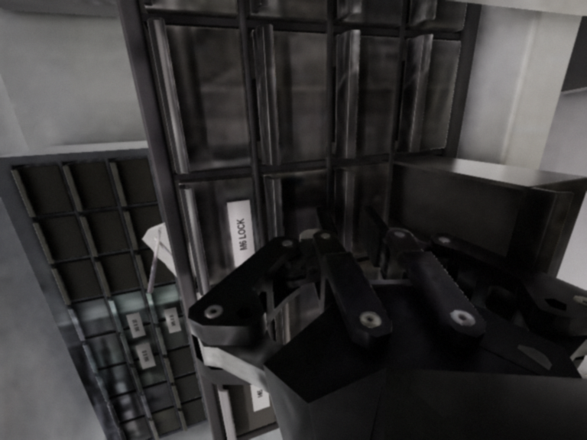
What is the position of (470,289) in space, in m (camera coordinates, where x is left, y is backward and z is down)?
(-0.079, -0.120, 0.031)

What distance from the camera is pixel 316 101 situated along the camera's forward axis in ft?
0.498

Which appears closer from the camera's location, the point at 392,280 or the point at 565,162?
the point at 392,280

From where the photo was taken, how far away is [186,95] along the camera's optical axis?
5.15 inches

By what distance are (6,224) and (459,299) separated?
1.634ft

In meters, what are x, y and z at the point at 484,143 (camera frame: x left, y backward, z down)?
(-0.127, -0.180, -0.051)

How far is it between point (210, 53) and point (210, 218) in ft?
0.271

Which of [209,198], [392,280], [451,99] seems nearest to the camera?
[392,280]

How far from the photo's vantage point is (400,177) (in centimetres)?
23.8

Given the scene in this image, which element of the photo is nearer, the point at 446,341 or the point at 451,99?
the point at 446,341

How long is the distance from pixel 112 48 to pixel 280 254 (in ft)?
1.604

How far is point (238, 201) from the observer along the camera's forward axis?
0.510 ft

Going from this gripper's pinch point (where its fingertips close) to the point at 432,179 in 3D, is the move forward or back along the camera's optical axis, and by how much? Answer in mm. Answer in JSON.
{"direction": "forward", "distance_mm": 31}

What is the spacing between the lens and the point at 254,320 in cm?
8.1

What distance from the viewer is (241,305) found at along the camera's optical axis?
0.086 metres

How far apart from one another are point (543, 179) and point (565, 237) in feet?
0.112

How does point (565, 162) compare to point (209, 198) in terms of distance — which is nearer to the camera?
point (209, 198)

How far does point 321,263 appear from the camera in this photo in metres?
0.110

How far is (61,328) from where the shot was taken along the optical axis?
1.184 ft

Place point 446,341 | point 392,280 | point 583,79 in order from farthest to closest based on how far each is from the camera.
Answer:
point 583,79
point 392,280
point 446,341

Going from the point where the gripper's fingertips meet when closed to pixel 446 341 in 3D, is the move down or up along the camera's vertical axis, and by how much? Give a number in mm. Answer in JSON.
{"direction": "down", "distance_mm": 33}

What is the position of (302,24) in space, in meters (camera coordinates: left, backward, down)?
(-0.005, -0.140, -0.101)

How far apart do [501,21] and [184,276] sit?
241mm

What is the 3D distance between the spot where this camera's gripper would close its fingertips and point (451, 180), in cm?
8.5

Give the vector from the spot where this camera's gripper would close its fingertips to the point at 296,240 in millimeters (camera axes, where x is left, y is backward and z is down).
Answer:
(31, 50, 9)

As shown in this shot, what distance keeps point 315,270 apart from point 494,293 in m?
0.075

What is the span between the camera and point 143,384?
0.428 m
